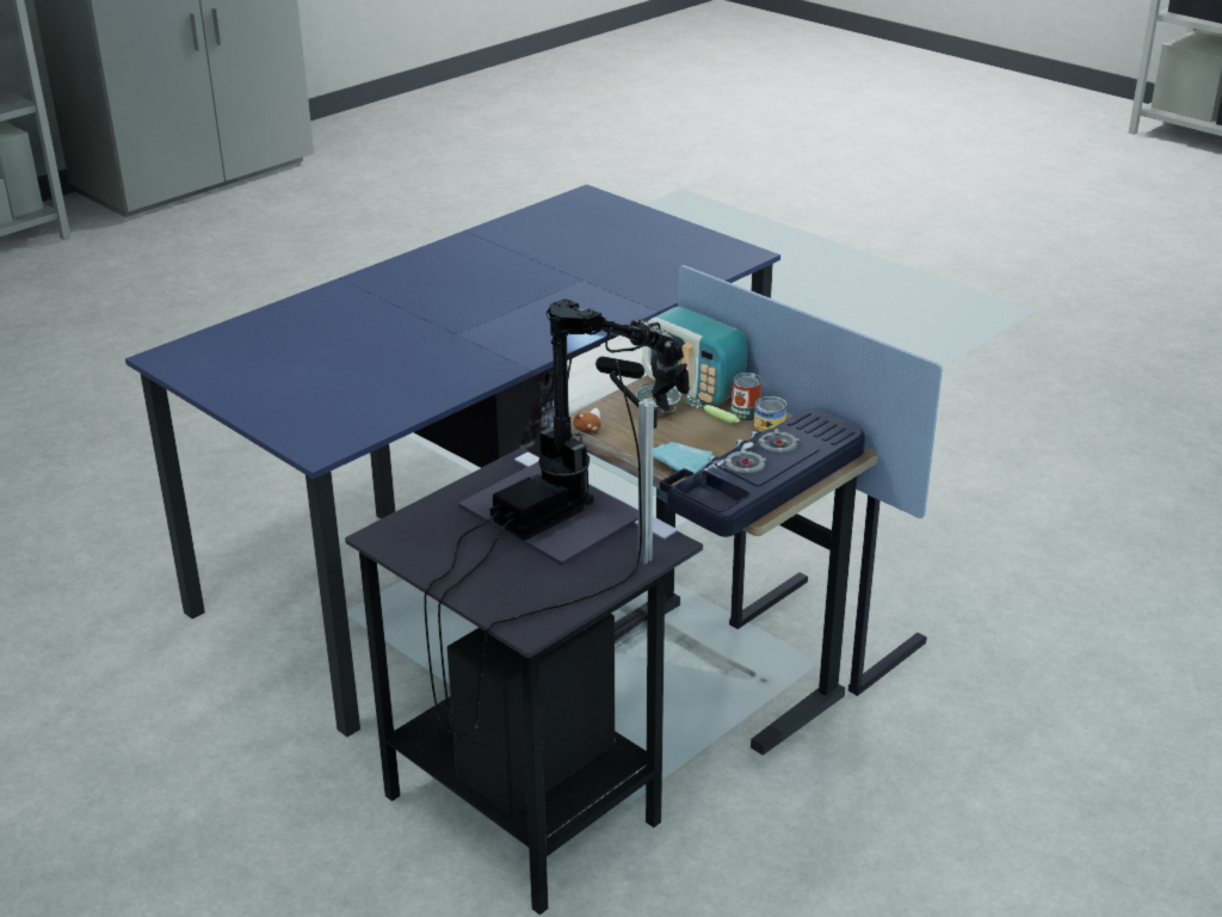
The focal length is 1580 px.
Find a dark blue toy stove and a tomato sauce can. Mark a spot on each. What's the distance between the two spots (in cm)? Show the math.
Dark blue toy stove: pixel (777, 468), depth ≈ 320.8 cm
Tomato sauce can: pixel (751, 382), depth ≈ 345.5 cm
Gap in the image plane ≈ 19.0 cm
Depth gap = 345.5 − 320.8 = 24.7 cm
Total distance = √(gap in the image plane² + depth gap²) = √(19.0² + 24.7²) = 31.2 cm
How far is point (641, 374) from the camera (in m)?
2.917
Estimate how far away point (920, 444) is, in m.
3.267
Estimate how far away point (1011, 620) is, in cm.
396.6
